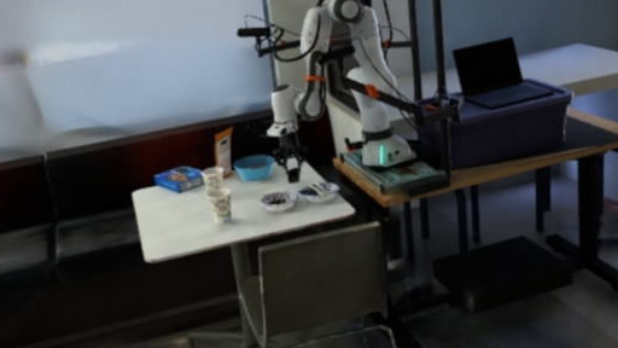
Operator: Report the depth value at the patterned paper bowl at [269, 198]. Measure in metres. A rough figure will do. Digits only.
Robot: 2.8
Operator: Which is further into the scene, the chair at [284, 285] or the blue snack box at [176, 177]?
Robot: blue snack box
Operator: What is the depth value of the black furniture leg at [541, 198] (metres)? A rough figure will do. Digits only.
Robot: 3.9
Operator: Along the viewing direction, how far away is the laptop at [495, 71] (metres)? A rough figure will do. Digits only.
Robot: 3.2
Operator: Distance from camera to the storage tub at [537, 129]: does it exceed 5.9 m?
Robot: no
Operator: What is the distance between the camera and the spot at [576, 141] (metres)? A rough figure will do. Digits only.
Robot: 3.1
